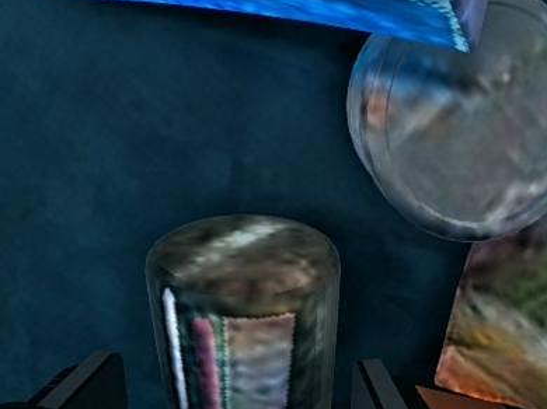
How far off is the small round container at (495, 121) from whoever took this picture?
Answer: Approximately 98 millimetres
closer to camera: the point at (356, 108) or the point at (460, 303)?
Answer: The point at (356, 108)
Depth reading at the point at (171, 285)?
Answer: Approximately 95 millimetres
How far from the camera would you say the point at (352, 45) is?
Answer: Approximately 119 millimetres
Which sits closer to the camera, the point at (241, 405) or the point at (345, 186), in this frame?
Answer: The point at (241, 405)
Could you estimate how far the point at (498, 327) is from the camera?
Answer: Approximately 123 millimetres
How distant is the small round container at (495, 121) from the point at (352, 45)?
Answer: Approximately 46 millimetres
